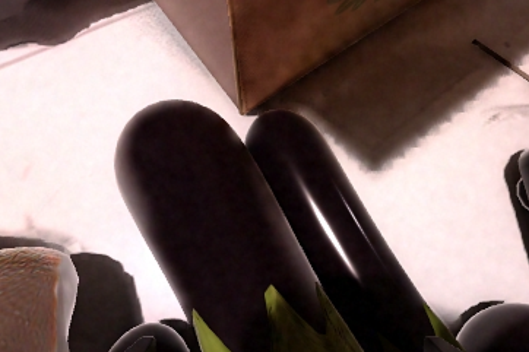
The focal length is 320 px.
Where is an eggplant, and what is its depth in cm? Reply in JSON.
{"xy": [291, 326], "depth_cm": 11.1}
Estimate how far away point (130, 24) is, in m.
0.314
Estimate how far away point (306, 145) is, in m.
0.205
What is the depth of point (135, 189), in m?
0.171
